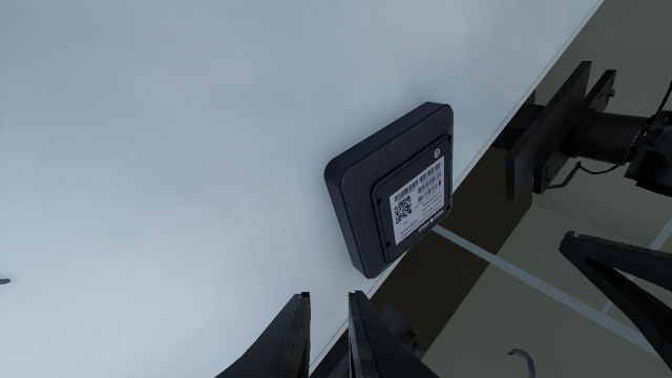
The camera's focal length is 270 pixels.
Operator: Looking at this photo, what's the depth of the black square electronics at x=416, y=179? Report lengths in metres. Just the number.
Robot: 0.184
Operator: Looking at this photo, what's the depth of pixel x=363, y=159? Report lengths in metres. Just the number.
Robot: 0.161
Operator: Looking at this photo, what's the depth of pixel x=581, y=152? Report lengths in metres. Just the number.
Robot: 0.363
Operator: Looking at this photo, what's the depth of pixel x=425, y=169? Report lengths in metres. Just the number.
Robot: 0.187
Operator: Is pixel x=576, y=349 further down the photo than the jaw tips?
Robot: yes
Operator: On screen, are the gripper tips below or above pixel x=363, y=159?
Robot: below
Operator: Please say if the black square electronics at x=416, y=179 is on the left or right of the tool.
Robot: right
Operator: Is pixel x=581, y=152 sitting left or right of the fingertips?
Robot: right
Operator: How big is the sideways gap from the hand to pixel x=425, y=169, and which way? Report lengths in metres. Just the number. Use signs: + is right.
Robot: 0.066
